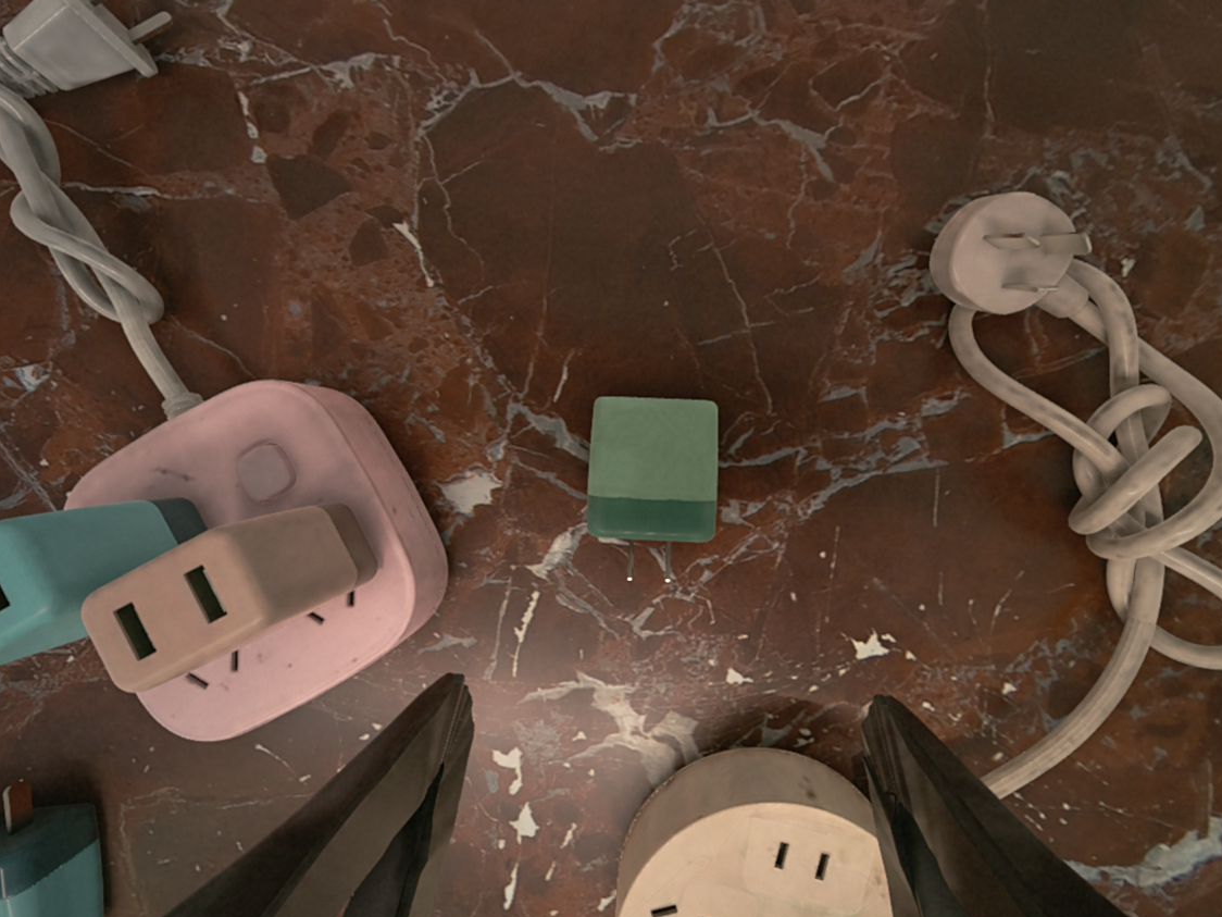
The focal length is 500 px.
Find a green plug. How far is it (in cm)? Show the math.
Location: (649, 467)
Edges: (588, 488), (716, 492)
Size in the image = √((716 - 588)² + (492 - 488)²) = 128 px
Real size ≈ 4.0 cm
Depth = focal length · real size / size in the image = 500 · 4.0 / 128 = 15.6 cm
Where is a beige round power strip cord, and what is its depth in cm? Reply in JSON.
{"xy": [1135, 648], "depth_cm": 16.2}
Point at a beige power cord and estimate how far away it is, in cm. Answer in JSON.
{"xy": [980, 243], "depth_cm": 15.2}
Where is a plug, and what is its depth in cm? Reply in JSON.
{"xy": [175, 635], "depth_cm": 10.9}
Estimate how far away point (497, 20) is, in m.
0.184
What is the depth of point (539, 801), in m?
0.183
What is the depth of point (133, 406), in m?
0.187
